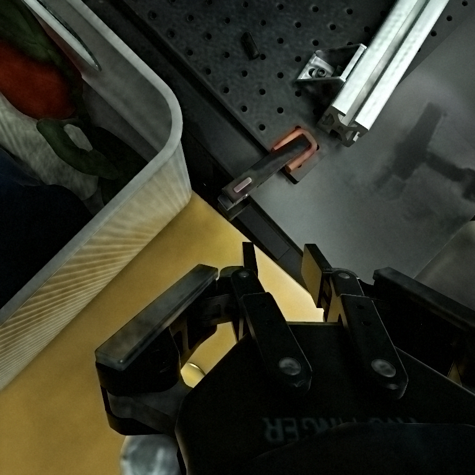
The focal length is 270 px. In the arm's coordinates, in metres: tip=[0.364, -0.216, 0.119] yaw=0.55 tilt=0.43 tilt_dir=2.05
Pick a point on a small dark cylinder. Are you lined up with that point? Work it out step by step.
Small dark cylinder: pixel (255, 49)
Going straight down, the gripper lands at: (256, 253)
Offset right in the image: about -0.009 m
Offset up in the image: about 0.196 m
Image right, in the arm's axes = (cos(yaw), sin(yaw)) = (cos(0.55), sin(0.55)) = (0.853, 0.523)
Image up, in the arm's axes = (-sin(yaw), cos(yaw)) = (-0.523, 0.853)
Move = offset right * image right + offset up * image up = -0.009 * (0.853, 0.523) + 0.196 * (-0.523, 0.853) = (-0.110, 0.162) m
Goal = tip + move = (0.364, -0.216) + (-0.110, 0.162) = (0.254, -0.054) m
Length of the move = sqrt((-0.110)^2 + 0.162^2) = 0.196 m
Lined up (within 0.02 m)? 0.196 >= 0.02, so no
